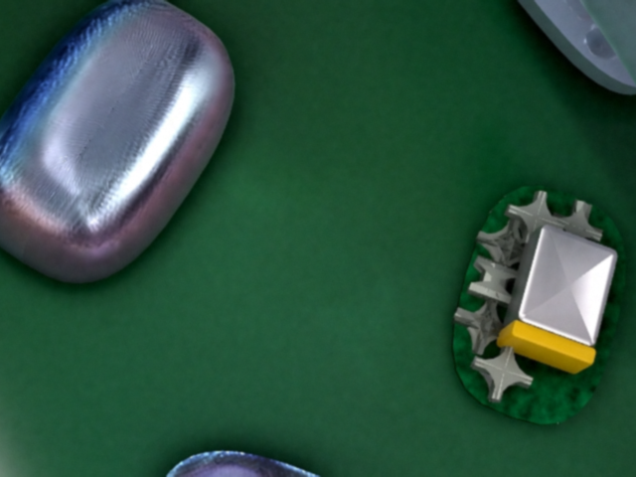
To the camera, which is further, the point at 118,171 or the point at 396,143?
the point at 396,143

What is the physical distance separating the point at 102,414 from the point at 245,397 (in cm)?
3.0

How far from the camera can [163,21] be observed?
0.30 meters

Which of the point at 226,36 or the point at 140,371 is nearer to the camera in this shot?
the point at 140,371

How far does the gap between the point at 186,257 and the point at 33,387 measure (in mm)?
42

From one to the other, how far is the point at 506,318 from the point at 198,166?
0.242 feet

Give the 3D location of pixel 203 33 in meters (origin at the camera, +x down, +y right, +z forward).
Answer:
(-0.043, -0.024, 0.301)

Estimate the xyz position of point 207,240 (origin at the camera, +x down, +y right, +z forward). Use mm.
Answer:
(1, -24, 306)

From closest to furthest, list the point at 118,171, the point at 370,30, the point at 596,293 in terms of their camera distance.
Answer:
1. the point at 118,171
2. the point at 596,293
3. the point at 370,30

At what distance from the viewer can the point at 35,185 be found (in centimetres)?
28.2

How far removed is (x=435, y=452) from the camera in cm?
30.2

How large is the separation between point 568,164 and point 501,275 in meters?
0.04

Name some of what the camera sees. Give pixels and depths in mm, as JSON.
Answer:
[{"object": "circuit board", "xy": [545, 357], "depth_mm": 305}, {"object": "closed glossy case", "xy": [107, 113], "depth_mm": 288}]

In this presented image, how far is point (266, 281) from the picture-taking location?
305 mm

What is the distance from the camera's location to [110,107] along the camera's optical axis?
288 millimetres

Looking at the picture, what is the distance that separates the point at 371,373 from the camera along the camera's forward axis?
0.998 ft

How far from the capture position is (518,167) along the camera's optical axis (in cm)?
32.5

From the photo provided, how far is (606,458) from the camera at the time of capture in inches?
12.15
